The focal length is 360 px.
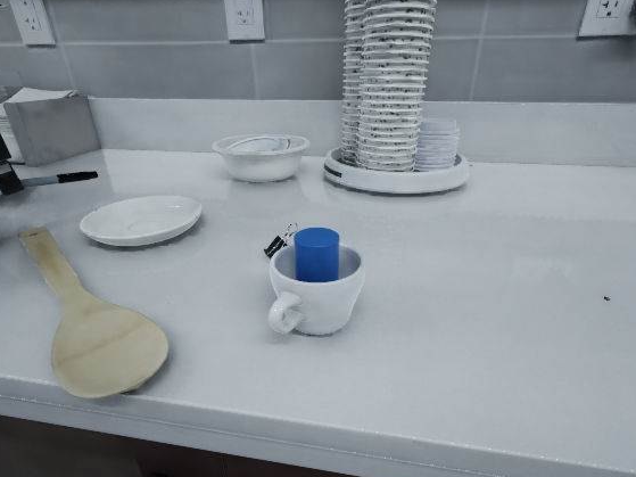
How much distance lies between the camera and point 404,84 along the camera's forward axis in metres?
0.45

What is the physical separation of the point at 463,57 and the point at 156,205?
1.831ft

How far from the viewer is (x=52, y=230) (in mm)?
399

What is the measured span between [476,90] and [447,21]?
12.4 centimetres

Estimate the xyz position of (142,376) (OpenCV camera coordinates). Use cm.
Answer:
(-9.5, 7.5, 19.1)

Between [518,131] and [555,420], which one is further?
[518,131]

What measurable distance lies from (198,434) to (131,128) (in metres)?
0.74

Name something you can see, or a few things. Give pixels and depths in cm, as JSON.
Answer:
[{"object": "wooden spoon", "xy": [101, 329], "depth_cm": 23.6}, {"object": "napkin holder", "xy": [72, 132], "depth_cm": 71.9}, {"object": "white plate", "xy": [176, 212], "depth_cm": 42.5}]

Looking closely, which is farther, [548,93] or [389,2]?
[548,93]

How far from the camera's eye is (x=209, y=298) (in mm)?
279

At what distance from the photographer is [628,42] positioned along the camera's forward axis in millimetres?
576

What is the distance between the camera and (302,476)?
0.690ft

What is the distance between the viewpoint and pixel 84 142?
0.75m

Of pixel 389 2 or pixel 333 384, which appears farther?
pixel 389 2

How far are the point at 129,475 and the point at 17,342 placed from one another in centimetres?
14.6

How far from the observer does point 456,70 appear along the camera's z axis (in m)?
0.63

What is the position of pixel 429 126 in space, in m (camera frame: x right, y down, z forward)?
(0.166, -0.165, 0.533)

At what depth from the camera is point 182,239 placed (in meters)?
0.38
